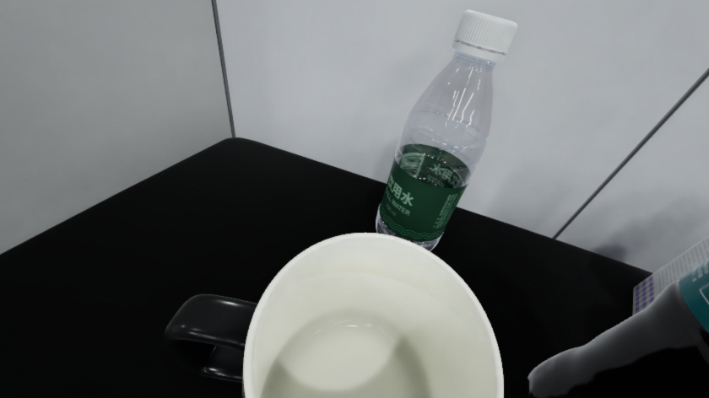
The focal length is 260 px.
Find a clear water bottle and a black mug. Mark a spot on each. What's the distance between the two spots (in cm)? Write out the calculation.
Clear water bottle: pixel (458, 135), depth ≈ 15.3 cm
Black mug: pixel (371, 389), depth ≈ 14.1 cm
Gap in the image plane ≈ 15.2 cm
Depth gap = 15.3 - 14.1 = 1.2 cm
Total distance = √(gap in the image plane² + depth gap²) = √(15.2² + 1.2²) = 15.2 cm
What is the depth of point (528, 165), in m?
0.254
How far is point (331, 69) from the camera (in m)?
0.250
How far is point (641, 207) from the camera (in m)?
0.250
